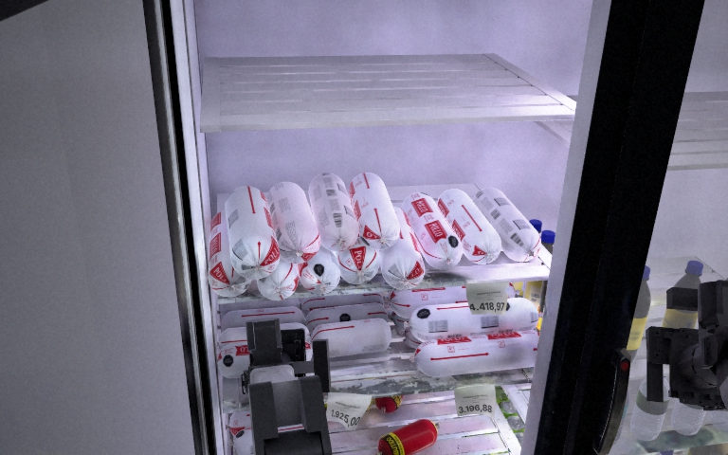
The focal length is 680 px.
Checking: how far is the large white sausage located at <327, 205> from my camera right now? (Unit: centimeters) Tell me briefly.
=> I'd say 120 centimeters.
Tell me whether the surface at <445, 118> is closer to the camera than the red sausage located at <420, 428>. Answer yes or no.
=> Yes.
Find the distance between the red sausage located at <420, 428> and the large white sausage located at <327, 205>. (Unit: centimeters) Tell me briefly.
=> 58 centimeters
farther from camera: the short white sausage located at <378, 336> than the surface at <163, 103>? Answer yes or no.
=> Yes.
